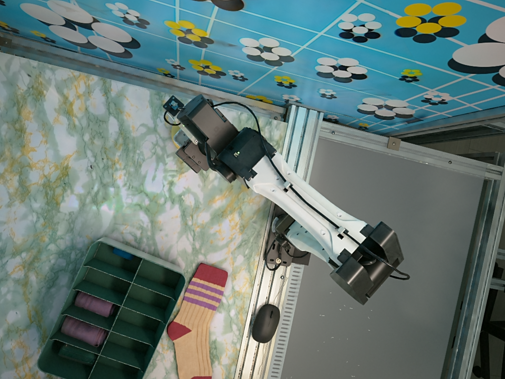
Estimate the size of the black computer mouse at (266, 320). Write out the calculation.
True size ≈ 9.9 cm
Opposite edges: (259, 342), (272, 304)
Size in pixels = √((272 - 259)² + (342 - 304)²) = 40 px
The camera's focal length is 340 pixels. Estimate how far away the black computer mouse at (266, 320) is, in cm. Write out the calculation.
Depth = focal length · true size / size in pixels = 340 · 9.9 / 40 = 84.2 cm
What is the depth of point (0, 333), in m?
0.793
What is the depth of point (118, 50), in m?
0.775
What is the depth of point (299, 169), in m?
0.892
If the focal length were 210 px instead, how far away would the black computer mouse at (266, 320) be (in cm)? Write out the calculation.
Depth = focal length · true size / size in pixels = 210 · 9.9 / 40 = 52.0 cm
